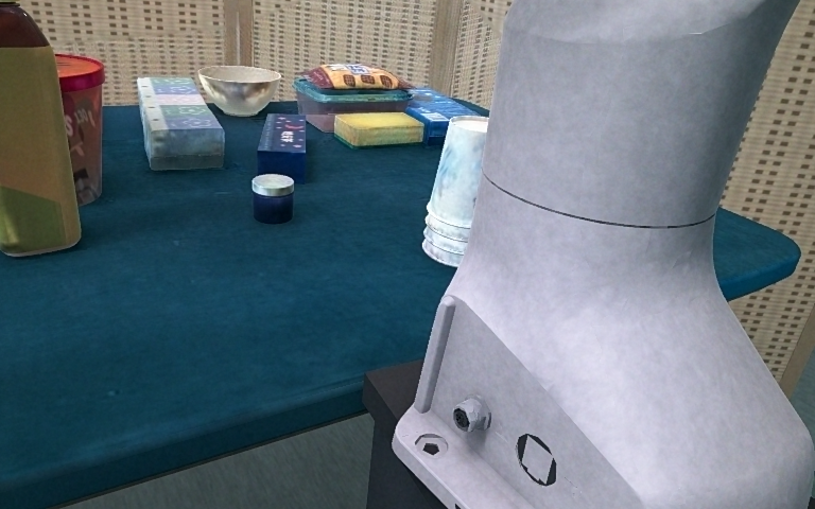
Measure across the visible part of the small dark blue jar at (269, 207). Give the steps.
Real span ≈ 3.8 cm
Opposite edges: (252, 207), (293, 207)
Apparent span = 293 - 252 = 41 px
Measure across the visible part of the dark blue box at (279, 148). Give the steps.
Real span ≈ 5.1 cm
Opposite edges: (258, 148), (305, 148)
Apparent span = 305 - 258 = 47 px
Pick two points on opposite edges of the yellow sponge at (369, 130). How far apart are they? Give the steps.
Real span ≈ 12.4 cm
Opposite edges: (334, 132), (423, 129)
Apparent span = √((423 - 334)² + (132 - 129)²) = 89 px
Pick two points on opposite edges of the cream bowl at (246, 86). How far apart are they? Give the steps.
Real span ≈ 9.8 cm
Opposite edges: (205, 91), (275, 91)
Apparent span = 275 - 205 = 70 px
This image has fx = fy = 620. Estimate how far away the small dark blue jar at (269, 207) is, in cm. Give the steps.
Depth = focal length · real span / apparent span = 620 · 3.8 / 41 = 57.5 cm
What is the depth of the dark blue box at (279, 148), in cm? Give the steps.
Depth = focal length · real span / apparent span = 620 · 5.1 / 47 = 67.3 cm
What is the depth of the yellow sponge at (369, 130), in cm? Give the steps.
Depth = focal length · real span / apparent span = 620 · 12.4 / 89 = 86.4 cm
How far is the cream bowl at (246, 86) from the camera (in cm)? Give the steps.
Depth = focal length · real span / apparent span = 620 · 9.8 / 70 = 86.8 cm
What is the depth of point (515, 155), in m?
0.264
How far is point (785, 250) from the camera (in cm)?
65.5
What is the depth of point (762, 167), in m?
1.045
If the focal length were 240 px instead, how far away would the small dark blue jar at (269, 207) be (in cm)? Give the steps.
Depth = focal length · real span / apparent span = 240 · 3.8 / 41 = 22.2 cm
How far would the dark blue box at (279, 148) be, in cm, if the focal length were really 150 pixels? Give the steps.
Depth = focal length · real span / apparent span = 150 · 5.1 / 47 = 16.3 cm
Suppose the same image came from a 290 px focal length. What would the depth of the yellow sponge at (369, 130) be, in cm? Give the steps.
Depth = focal length · real span / apparent span = 290 · 12.4 / 89 = 40.4 cm
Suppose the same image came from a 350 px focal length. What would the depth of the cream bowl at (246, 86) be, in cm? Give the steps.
Depth = focal length · real span / apparent span = 350 · 9.8 / 70 = 49.0 cm
